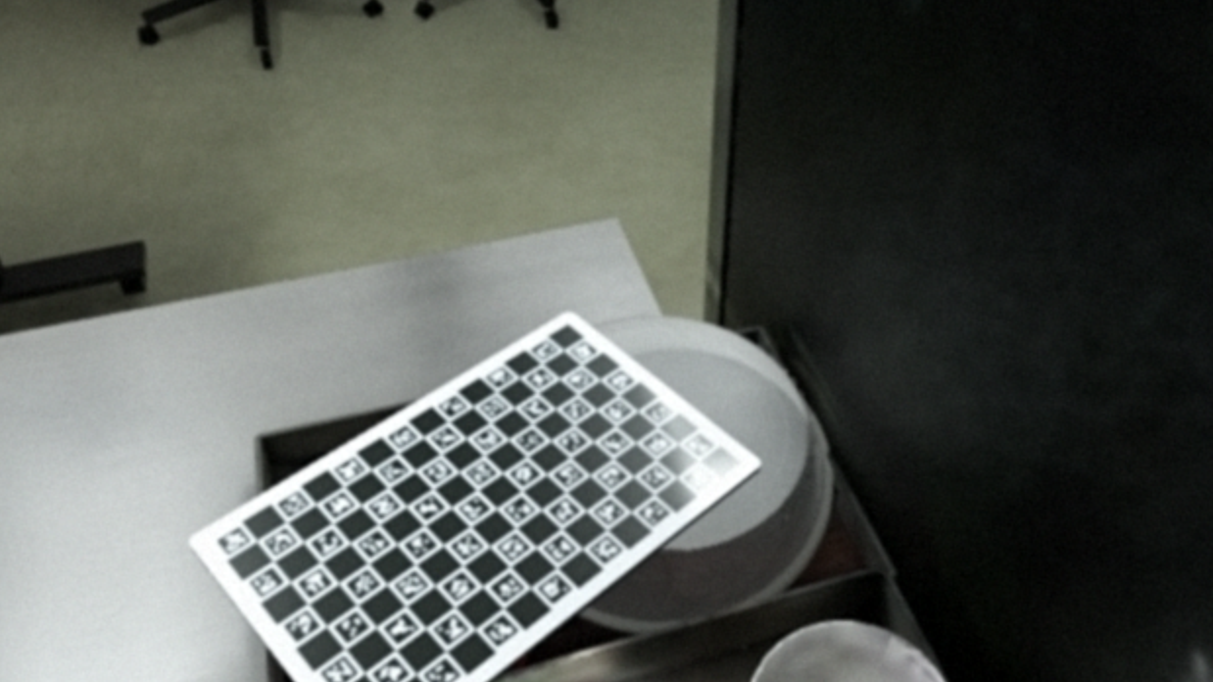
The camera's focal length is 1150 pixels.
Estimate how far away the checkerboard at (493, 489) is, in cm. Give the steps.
Actual span ≈ 29.8 cm
Edges: (278, 660), (644, 370)
Apparent span = √((644 - 278)² + (660 - 370)²) = 467 px
Distance from the camera = focal length × actual span / apparent span = 1150 × 29.8 / 467 = 73.4 cm
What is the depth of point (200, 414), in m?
0.92
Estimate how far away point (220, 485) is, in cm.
86.3
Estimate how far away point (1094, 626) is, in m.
0.56
